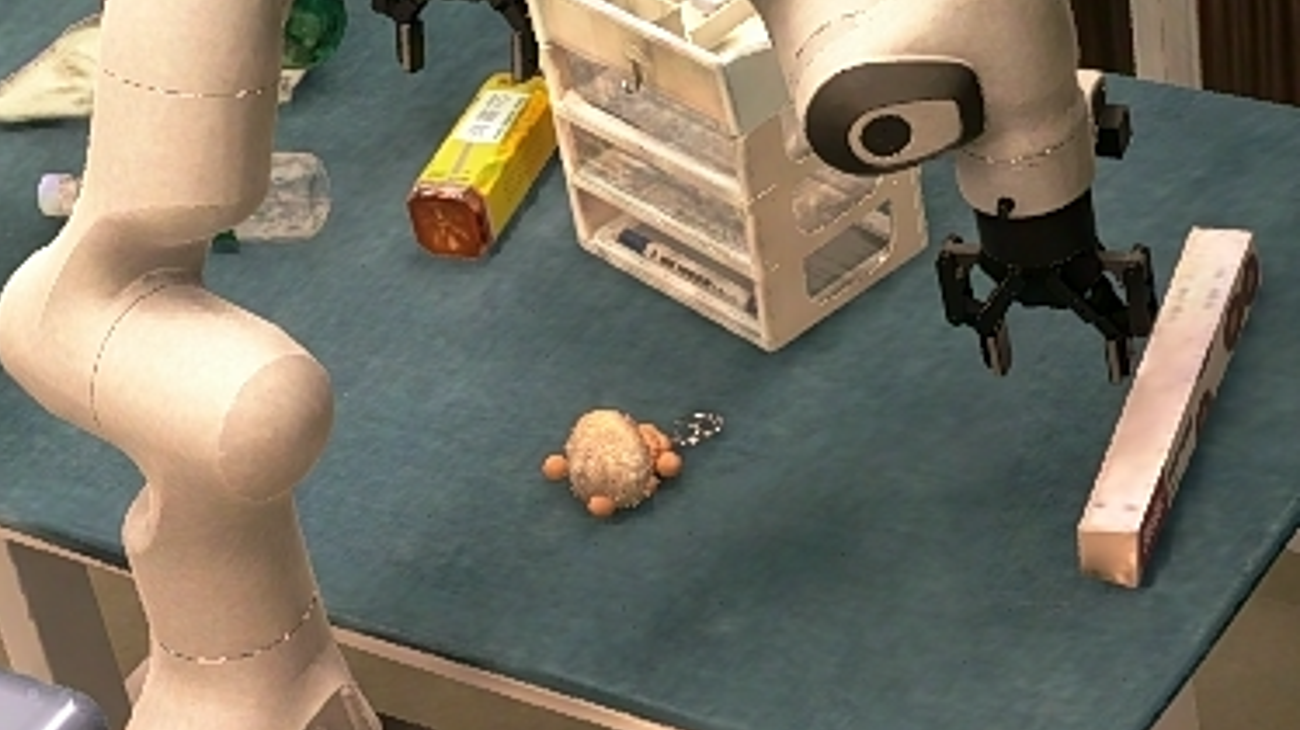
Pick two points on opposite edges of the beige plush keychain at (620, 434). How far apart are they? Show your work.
True span: about 6.8 cm
Edges: (594, 410), (666, 476)
Span in the image = sqrt((666 - 594)^2 + (476 - 410)^2) = 98 px
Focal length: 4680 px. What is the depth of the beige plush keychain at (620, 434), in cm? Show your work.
Depth = focal length * true span / span in the image = 4680 * 6.8 / 98 = 324.7 cm
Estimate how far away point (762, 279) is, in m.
3.261
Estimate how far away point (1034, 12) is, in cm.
287.1
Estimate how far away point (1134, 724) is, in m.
2.933
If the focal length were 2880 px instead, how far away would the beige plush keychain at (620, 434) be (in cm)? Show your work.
Depth = focal length * true span / span in the image = 2880 * 6.8 / 98 = 199.8 cm
